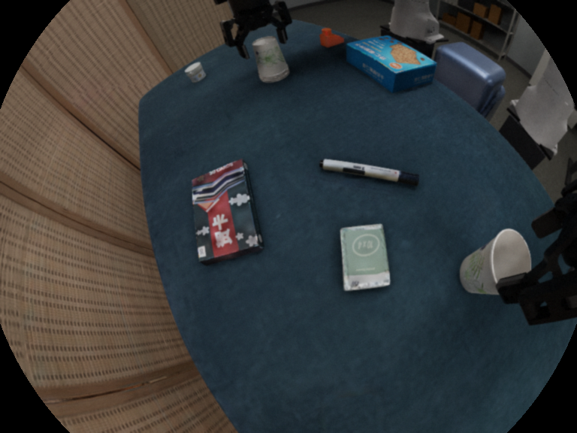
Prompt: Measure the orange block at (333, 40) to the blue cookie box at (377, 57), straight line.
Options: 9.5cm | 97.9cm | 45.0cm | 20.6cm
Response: 20.6cm

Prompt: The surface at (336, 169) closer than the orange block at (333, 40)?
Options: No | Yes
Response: Yes

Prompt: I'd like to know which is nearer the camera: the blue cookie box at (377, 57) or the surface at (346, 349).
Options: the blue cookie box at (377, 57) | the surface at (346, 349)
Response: the surface at (346, 349)

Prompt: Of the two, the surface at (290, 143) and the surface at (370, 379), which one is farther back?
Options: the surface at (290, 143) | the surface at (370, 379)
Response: the surface at (290, 143)

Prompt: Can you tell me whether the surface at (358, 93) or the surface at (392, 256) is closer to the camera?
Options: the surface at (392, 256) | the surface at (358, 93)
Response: the surface at (392, 256)

